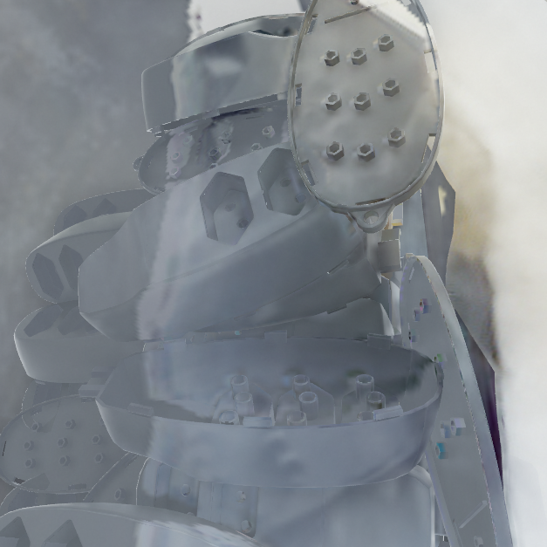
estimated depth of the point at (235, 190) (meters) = 0.219
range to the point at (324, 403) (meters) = 0.206
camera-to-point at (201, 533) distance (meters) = 0.177
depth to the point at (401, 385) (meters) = 0.210
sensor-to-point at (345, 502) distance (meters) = 0.197
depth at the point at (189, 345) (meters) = 0.220
